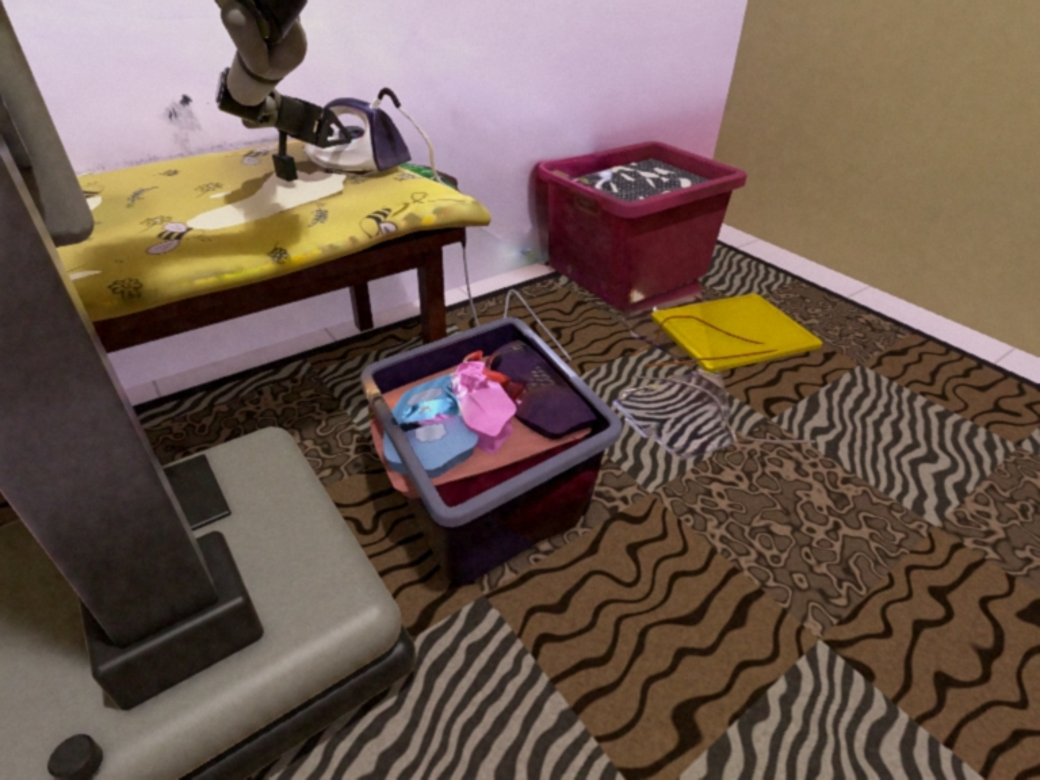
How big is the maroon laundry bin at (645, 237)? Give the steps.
Actual size ≈ 55.6 cm
Opposite edges: (548, 241), (728, 205)
Size in pixels = sqrt((728 - 548)^2 + (241 - 205)^2) = 184 px
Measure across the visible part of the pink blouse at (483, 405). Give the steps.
Actual size ≈ 8.7 cm
Opposite edges: (461, 415), (506, 395)
Size in pixels = sqrt((506 - 461)^2 + (415 - 395)^2) = 49 px
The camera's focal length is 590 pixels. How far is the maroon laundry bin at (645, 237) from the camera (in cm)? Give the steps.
Depth = focal length * actual size / size in pixels = 590 * 55.6 / 184 = 178.3 cm
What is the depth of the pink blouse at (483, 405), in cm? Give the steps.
Depth = focal length * actual size / size in pixels = 590 * 8.7 / 49 = 104.8 cm
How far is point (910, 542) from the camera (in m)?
1.118
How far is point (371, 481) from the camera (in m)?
1.192
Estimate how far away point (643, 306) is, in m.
1.779
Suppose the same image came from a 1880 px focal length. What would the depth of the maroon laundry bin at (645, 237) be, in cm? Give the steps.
Depth = focal length * actual size / size in pixels = 1880 * 55.6 / 184 = 568.1 cm
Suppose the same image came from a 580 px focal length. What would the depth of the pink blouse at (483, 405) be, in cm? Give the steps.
Depth = focal length * actual size / size in pixels = 580 * 8.7 / 49 = 103.0 cm
